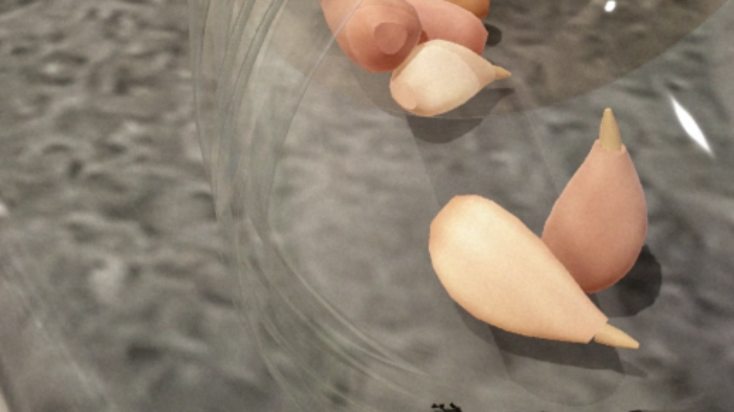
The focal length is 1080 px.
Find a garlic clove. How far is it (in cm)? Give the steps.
Pixel: (371, 33)
Edges: (347, 39), (418, 39)
Size in the image = 418 - 347 = 71 px
Real size: about 1.2 cm
Depth = focal length * real size / size in the image = 1080 * 1.2 / 71 = 18.3 cm
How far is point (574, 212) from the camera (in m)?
0.149
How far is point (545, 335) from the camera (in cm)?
14.6
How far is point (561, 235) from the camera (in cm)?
15.2
